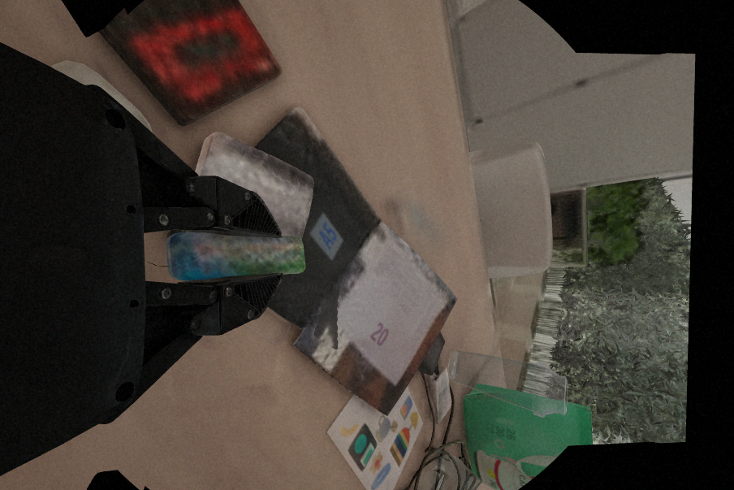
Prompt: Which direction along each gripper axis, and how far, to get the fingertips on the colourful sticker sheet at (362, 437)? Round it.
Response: Right: 5 cm / down: 26 cm / forward: 18 cm.

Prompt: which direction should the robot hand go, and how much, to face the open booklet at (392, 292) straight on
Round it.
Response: Right: 10 cm / down: 6 cm.

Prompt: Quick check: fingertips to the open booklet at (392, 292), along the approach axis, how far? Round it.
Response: 21 cm.

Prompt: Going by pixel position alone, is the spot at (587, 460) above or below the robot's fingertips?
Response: Below.

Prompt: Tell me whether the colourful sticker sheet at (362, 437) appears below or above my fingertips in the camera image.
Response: Below.

